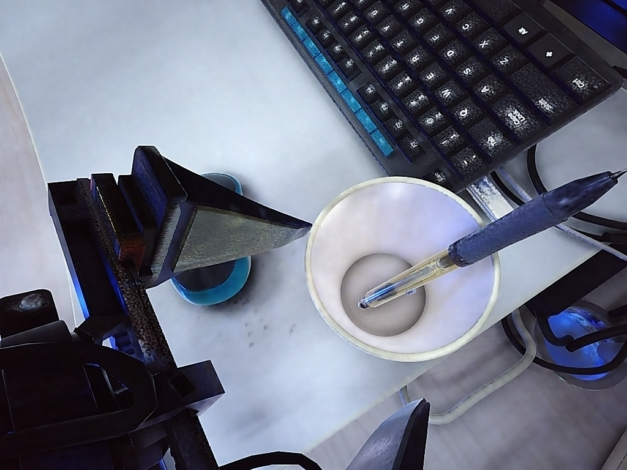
What's the length of the vector from the spot at pixel 567,77 to the pen near 491,235?
Answer:
about 15.0 cm
When you look at this picture and think about how far things are from the camera, which would you say is nearer, the pen near 491,235 or the spot at pixel 187,446?
Answer:
the spot at pixel 187,446
Under 43 cm from the camera, the spot at pixel 567,77? True or false?
Answer:
true
I want to know how far the spot at pixel 341,132 is from the camera.
Answer:
about 26.2 cm
